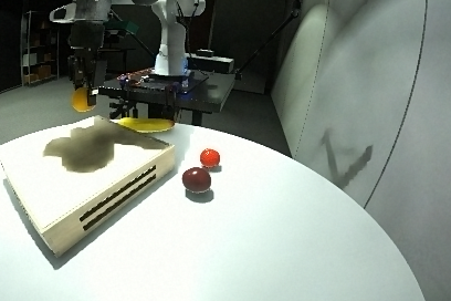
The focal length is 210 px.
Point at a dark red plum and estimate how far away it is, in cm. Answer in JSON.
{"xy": [200, 176], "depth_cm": 35.6}
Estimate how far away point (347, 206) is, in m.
0.393
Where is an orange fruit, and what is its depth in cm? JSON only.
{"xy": [79, 96], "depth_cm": 35.9}
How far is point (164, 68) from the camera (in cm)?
88.5
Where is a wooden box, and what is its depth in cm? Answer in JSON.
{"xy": [60, 176], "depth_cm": 25.7}
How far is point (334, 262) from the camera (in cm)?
26.1
